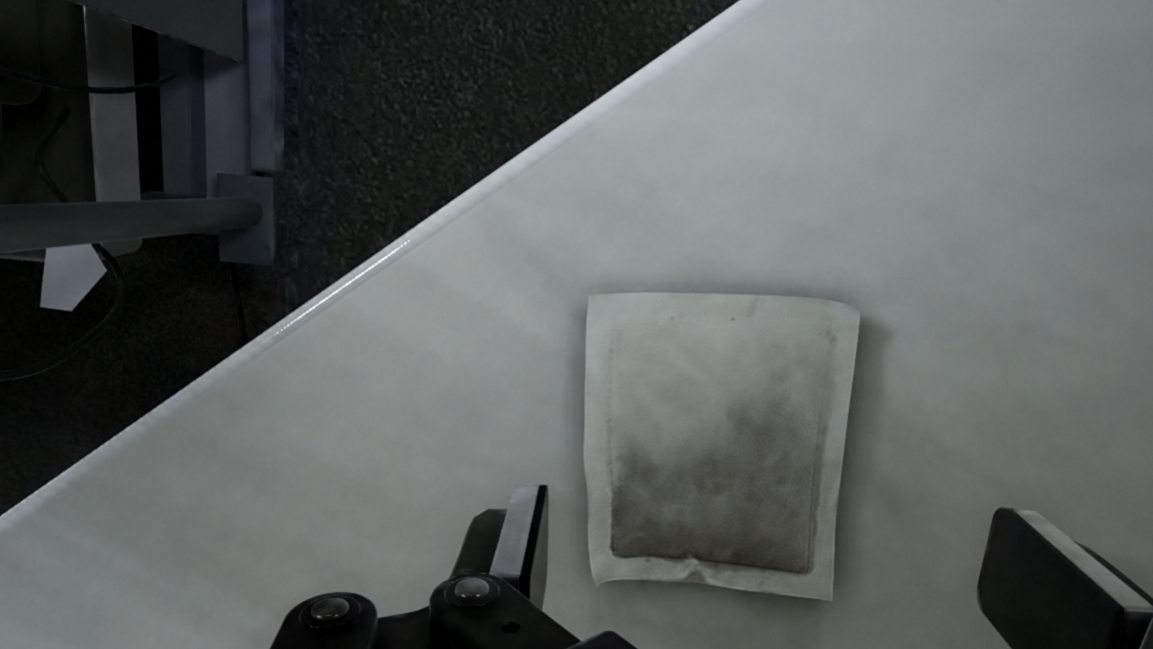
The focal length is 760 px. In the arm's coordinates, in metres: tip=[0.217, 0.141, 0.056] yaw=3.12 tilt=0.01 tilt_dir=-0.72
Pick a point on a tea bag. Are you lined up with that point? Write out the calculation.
Tea bag: pixel (686, 500)
Spot straight below the gripper: (732, 464)
Offset right in the picture ~ -0.011 m
Offset up in the picture ~ -0.010 m
Picture right, in the arm's axes = (cos(yaw), sin(yaw)) = (cos(3.12), sin(3.12)) = (-1.000, 0.022)
Picture up, in the arm's axes = (-sin(yaw), cos(yaw)) = (-0.022, -1.000)
Move = offset right * picture right + offset up * picture up = -0.011 * (-1.000, 0.022) + (-0.010) * (-0.022, -1.000) = (0.011, 0.010) m
Goal = tip + move = (0.217, 0.141) + (0.011, 0.010) = (0.228, 0.151) m
Length of the move = sqrt(0.011**2 + 0.010**2) = 0.015 m
Lined up (within 0.02 m)? 0.015 < 0.02, so yes
